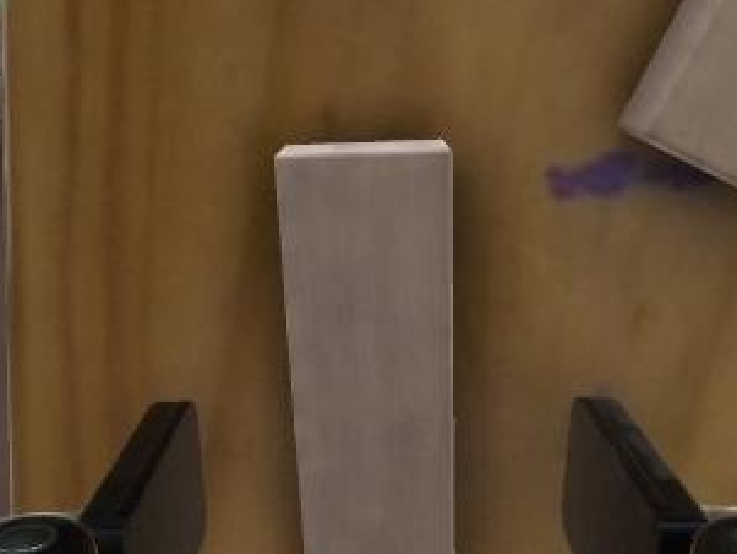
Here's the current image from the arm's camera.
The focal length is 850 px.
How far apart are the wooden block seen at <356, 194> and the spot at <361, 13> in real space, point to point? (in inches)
Roughly 1.1 in in a straight line.
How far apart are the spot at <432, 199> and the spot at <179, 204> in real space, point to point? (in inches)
Roughly 1.7 in in a straight line.
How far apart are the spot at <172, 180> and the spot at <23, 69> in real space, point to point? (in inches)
Roughly 1.1 in in a straight line.
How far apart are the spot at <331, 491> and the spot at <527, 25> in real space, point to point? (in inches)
Roughly 3.0 in in a straight line.
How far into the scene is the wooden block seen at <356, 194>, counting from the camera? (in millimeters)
Roughly 123 mm.
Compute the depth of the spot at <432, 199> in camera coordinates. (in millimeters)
The spot at <432, 199> sits about 123 mm away.
